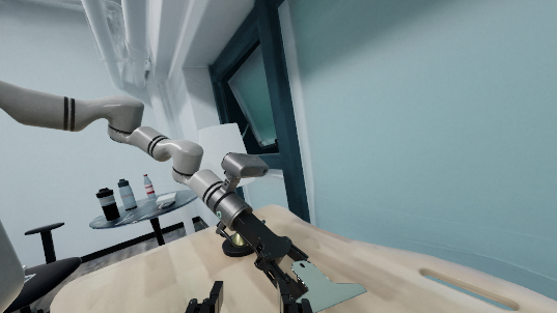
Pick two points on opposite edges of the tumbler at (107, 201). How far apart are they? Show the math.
Actual size ≈ 23.2 cm
Endpoints: (102, 187), (113, 219)
Apparent size = sqrt((113 - 102)^2 + (219 - 187)^2) = 34 px
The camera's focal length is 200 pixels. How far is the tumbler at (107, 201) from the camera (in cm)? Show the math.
Distance from the camera = focal length * actual size / apparent size = 200 * 23.2 / 34 = 136.5 cm
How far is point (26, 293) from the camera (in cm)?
121.3
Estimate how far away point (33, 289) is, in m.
1.24
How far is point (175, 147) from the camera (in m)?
0.41
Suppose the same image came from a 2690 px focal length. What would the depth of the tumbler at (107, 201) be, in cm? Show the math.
Distance from the camera = focal length * actual size / apparent size = 2690 * 23.2 / 34 = 1835.5 cm
